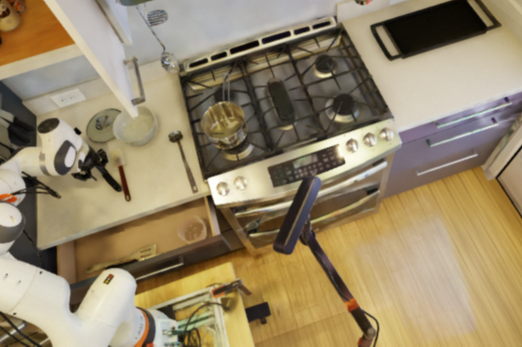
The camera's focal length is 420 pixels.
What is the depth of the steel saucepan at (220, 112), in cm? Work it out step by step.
Actual span ≈ 16.8 cm
Edges: (199, 122), (240, 105)
Span in the image = √((240 − 199)² + (122 − 105)²) = 44 px
Distance from the camera = focal length × actual span / span in the image = 420 × 16.8 / 44 = 160.4 cm
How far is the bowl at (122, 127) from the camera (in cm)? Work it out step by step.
Actual span ≈ 18.5 cm
Edges: (114, 134), (156, 120)
Span in the image = √((156 − 114)² + (134 − 120)²) = 44 px
Distance from the camera = focal length × actual span / span in the image = 420 × 18.5 / 44 = 176.6 cm
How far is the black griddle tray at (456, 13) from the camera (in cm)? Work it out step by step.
Actual span ≈ 52.7 cm
Edges: (378, 44), (489, 10)
Span in the image = √((489 − 378)² + (44 − 10)²) = 116 px
Distance from the camera = focal length × actual span / span in the image = 420 × 52.7 / 116 = 190.8 cm
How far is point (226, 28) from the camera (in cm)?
181.3
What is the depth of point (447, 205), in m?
2.394
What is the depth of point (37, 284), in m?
0.941
